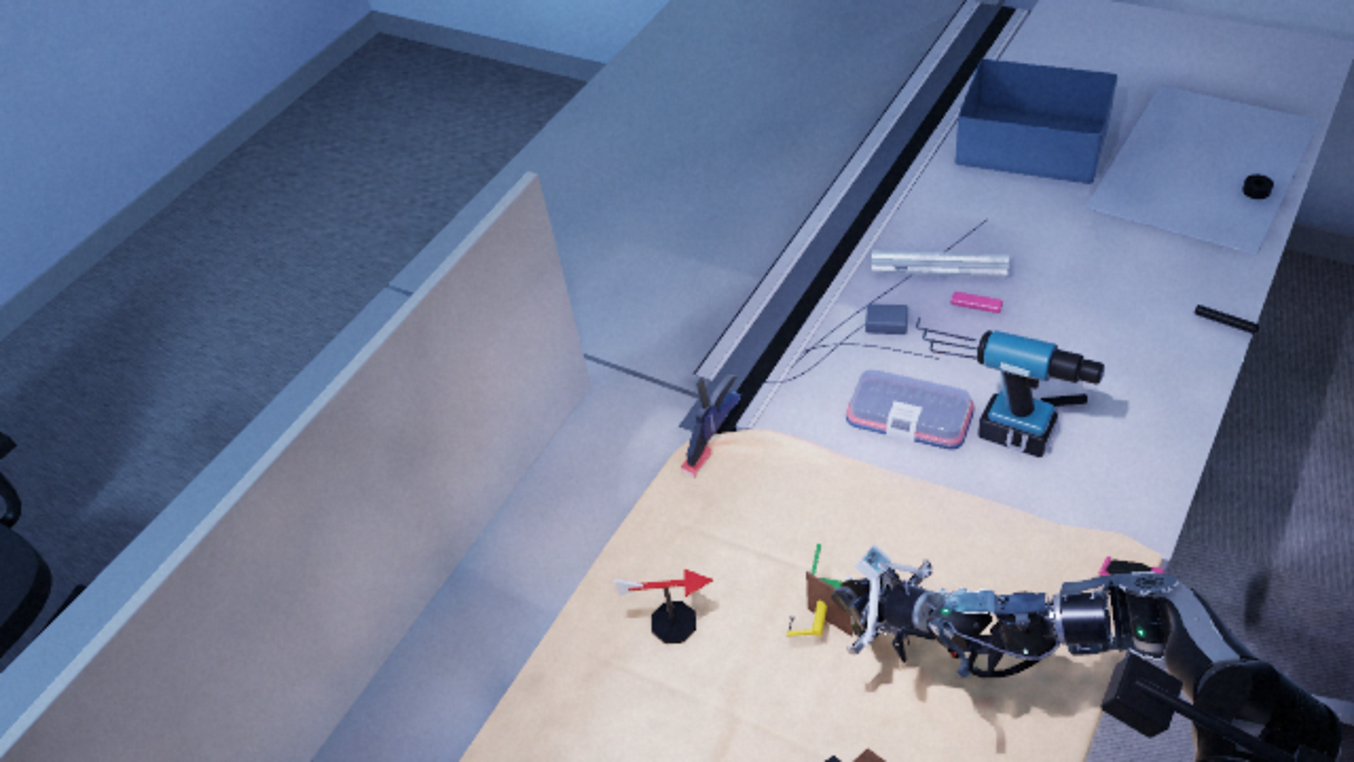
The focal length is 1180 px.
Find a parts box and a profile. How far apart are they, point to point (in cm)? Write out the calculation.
Parts box: at (1029, 98), depth ≈ 234.0 cm
Profile: at (931, 263), depth ≈ 205.9 cm
Difference across the image ≈ 43.8 cm
Depth difference = 234.0 − 205.9 = 28.1 cm
Total distance = √(difference across the image² + depth difference²) = √(43.8² + 28.1²) = 52.0 cm
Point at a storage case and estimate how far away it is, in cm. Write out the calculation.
Position in the image: (917, 418)
Edges: (852, 396), (970, 422)
Apparent size = √((970 − 852)² + (422 − 396)²) = 121 px
Real size ≈ 18.5 cm
Distance = focal length × real size ÷ apparent size = 1180 × 18.5 ÷ 121 = 180.4 cm
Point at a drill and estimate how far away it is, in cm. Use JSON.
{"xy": [1001, 426], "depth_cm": 178.2}
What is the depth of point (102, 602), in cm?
181.0
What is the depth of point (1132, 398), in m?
1.845
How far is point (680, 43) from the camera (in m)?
2.685
